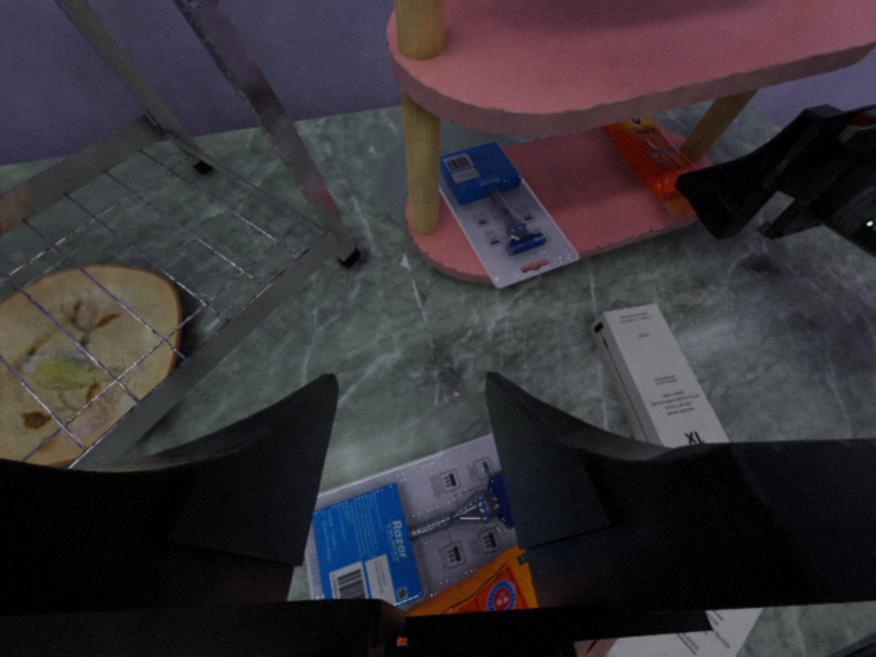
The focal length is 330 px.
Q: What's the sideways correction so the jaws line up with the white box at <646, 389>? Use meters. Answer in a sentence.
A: I need to move sideways to line up with the white box at <646, 389>, and the move is 0.194 meters right.
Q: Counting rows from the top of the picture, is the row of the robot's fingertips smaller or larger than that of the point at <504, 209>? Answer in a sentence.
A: The row number is larger for the robot's fingertips.
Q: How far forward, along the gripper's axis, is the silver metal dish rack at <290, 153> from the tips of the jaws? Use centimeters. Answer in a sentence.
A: For the fingertips to be even with the silver metal dish rack at <290, 153>, the arm must advance 17.9 centimeters.
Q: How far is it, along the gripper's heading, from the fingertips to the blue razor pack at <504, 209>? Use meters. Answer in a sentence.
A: The axial distance from the jaws to the blue razor pack at <504, 209> is 0.251 meters.
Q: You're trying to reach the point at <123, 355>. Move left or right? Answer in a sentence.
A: The lateral correction needed for the point at <123, 355> is to the left.
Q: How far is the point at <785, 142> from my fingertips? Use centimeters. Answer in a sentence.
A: The gap between the jaw tips and the point at <785, 142> is about 32.6 centimeters.
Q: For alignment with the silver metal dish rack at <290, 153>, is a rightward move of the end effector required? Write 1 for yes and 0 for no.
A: 0
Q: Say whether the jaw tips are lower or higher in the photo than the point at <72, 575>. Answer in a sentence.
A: In the photo, the jaw tips appear higher than the point at <72, 575>.
